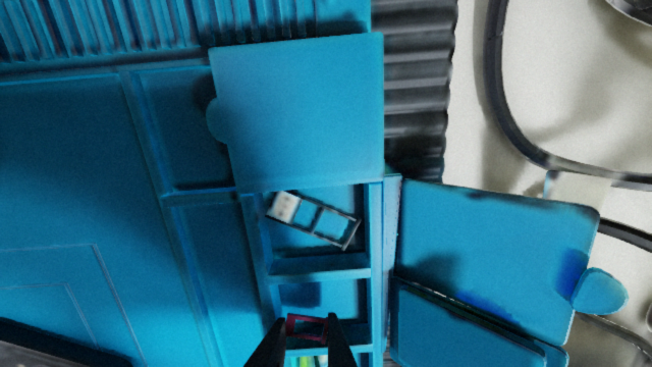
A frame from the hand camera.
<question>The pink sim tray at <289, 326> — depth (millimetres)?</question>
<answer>The depth is 95 millimetres.</answer>
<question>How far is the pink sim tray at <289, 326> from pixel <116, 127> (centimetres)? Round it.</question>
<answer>It comes to 11 centimetres.</answer>
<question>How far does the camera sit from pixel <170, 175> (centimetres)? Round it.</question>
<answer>Around 9 centimetres.</answer>
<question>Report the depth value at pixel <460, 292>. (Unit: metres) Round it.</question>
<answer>That's 0.07 metres.</answer>
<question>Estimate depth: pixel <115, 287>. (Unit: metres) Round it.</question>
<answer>0.10 metres from the camera.</answer>
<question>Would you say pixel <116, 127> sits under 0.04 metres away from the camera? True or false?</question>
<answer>False</answer>
